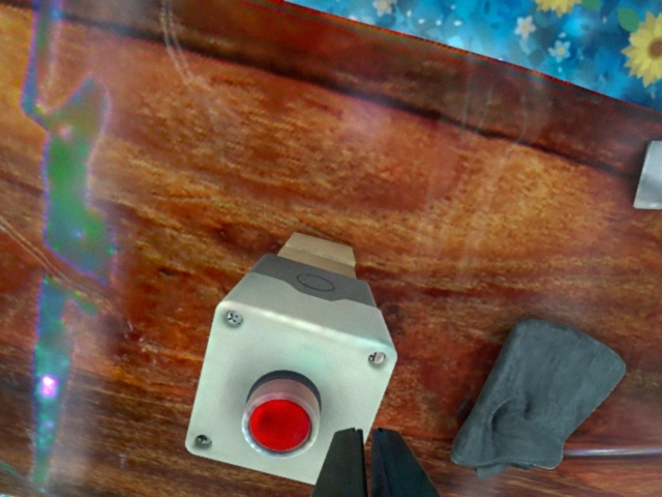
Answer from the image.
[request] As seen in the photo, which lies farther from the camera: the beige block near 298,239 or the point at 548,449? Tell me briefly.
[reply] Probably the point at 548,449.
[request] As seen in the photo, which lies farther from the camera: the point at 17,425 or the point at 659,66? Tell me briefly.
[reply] Probably the point at 17,425.
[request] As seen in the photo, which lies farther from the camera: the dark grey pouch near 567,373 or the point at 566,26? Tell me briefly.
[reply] Probably the dark grey pouch near 567,373.
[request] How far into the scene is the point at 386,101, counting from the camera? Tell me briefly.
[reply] Somewhere near 0.285 meters.
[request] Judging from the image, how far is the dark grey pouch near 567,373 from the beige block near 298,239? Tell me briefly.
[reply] Straight line: 0.307 meters.
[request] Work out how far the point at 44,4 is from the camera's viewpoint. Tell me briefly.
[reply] I'd say 0.269 meters.
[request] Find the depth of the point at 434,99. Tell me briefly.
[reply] I'd say 0.284 meters.
